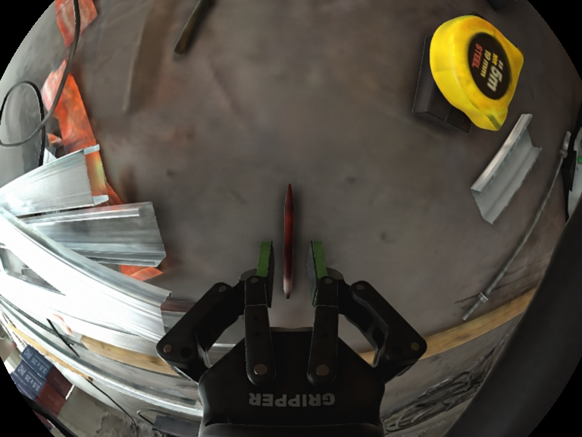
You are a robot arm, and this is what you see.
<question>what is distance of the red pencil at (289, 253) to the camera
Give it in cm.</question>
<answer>17.5 cm</answer>
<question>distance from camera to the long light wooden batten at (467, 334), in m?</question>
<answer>0.219 m</answer>
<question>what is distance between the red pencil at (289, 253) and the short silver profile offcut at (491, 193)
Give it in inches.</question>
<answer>8.5 in</answer>
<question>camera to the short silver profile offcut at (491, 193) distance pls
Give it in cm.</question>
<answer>16.3 cm</answer>
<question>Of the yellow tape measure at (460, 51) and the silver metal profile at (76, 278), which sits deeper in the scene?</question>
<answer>the silver metal profile</answer>
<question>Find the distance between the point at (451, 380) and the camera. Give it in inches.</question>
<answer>12.1 in</answer>
